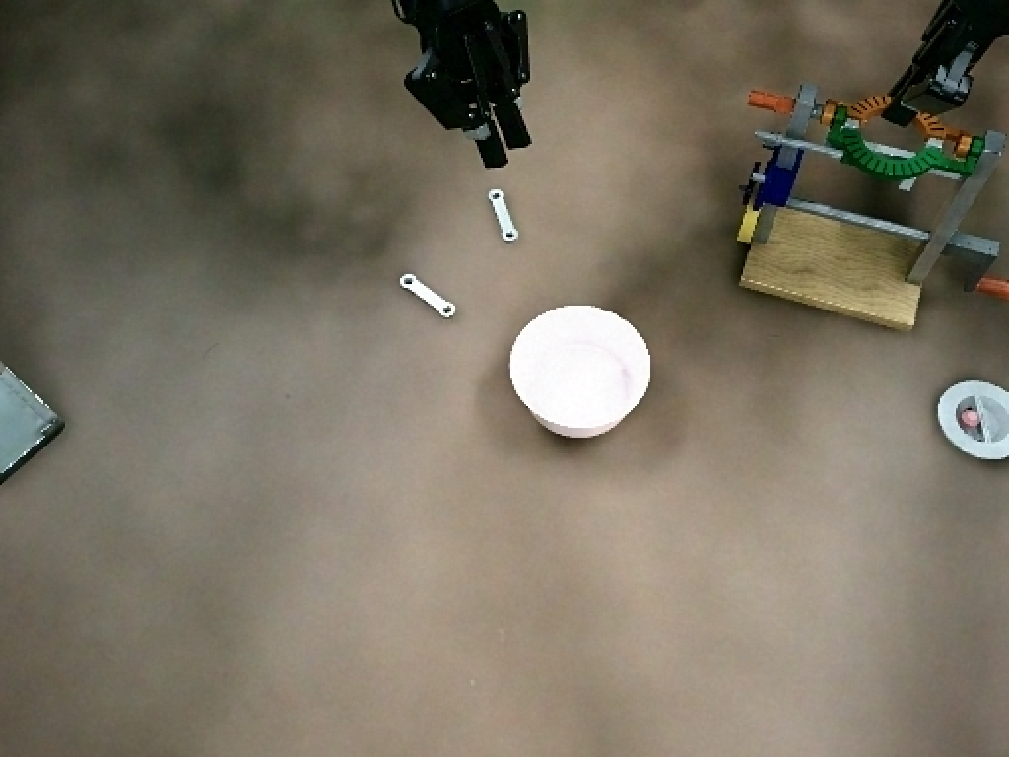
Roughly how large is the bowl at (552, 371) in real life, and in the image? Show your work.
True size: about 11.7 cm
Opposite edges: (533, 321), (626, 414)
Apparent size = sqrt((626 - 533)^2 + (414 - 321)^2) = 132 px
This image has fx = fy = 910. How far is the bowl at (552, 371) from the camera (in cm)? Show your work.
Distance = focal length * true size / apparent size = 910 * 11.7 / 132 = 80.7 cm
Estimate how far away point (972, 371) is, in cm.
82.0
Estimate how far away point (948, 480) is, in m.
0.772
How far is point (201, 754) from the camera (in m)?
0.690
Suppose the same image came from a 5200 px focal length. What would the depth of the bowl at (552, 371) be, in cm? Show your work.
Distance = focal length * true size / apparent size = 5200 * 11.7 / 132 = 460.9 cm
